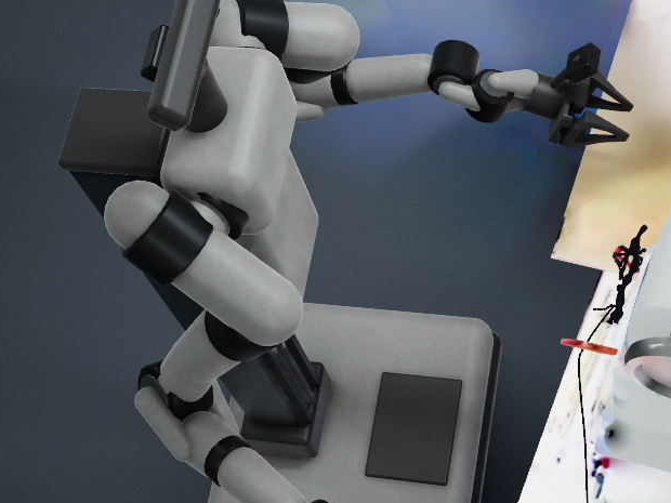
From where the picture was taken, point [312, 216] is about one hundred ninety-five centimetres away.
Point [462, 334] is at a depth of two hundred sixty-one centimetres.
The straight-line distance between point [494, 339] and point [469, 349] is eleven centimetres.
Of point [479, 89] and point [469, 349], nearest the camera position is point [479, 89].
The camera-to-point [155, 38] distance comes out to one hundred fifty-one centimetres.
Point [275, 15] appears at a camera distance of one hundred seventy centimetres.
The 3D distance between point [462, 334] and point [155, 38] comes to one hundred twenty-four centimetres.
